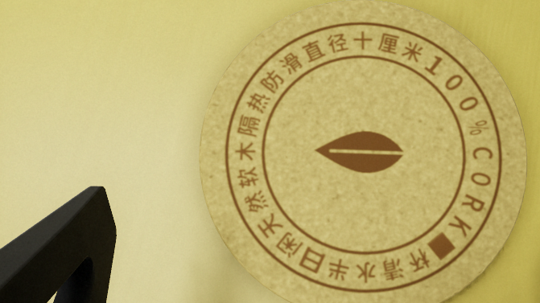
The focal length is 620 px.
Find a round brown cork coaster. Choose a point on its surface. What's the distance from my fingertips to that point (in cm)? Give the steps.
Where the fingertips would meet: at (347, 208), depth ≈ 13.0 cm
Round brown cork coaster: at (387, 164), depth ≈ 18.7 cm
Forward = object depth − fingertip depth = 18.7 − 13.0 = 5.7 cm
Right of the fingertips ≈ 1.6 cm
Down from the fingertips ≈ -1.0 cm
Total distance = √(forward² + right² + down²) = √(5.7² + 1.6² + (-1.0)²) = 6.0 cm
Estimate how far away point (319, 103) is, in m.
0.190
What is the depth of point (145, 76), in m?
0.197
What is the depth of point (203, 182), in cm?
18.5
